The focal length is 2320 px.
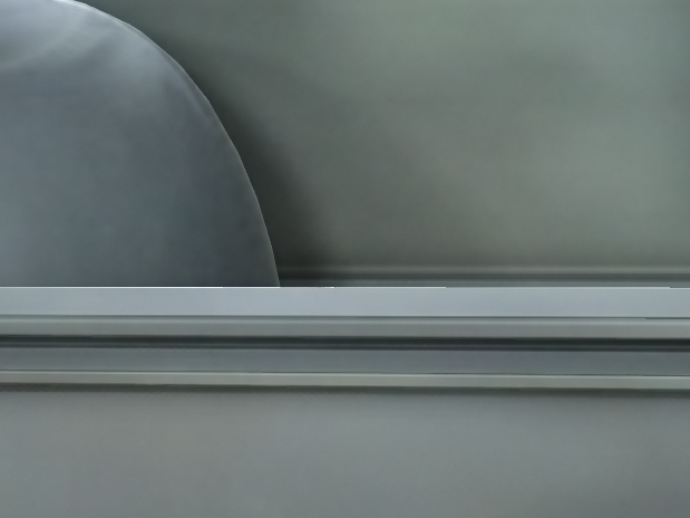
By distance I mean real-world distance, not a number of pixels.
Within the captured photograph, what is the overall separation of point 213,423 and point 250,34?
0.883 feet

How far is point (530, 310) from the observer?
35.3 centimetres

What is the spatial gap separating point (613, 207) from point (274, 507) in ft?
0.896

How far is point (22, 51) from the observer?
1.766ft

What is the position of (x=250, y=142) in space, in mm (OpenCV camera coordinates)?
(-26, -33, 646)

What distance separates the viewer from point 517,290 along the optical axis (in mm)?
360

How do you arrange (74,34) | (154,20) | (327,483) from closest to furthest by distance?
1. (327,483)
2. (74,34)
3. (154,20)

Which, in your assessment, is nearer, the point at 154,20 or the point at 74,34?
the point at 74,34

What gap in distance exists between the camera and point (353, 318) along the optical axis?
13.97 inches

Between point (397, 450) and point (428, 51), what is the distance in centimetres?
26.7

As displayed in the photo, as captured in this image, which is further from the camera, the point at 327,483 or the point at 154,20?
the point at 154,20

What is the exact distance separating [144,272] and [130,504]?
145 mm

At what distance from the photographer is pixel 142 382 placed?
0.365 metres

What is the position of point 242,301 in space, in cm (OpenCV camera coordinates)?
(-1.6, 0.7, 36.3)

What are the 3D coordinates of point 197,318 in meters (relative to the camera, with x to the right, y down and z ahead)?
(-0.023, 0.009, 0.359)

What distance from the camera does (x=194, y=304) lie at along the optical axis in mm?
363

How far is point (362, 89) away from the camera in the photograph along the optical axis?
2.083 feet

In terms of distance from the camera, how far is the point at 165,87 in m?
0.554

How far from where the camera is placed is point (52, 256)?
516 millimetres

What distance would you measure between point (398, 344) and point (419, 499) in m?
0.029

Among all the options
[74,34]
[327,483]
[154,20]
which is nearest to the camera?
[327,483]

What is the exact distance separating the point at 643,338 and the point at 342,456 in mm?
57
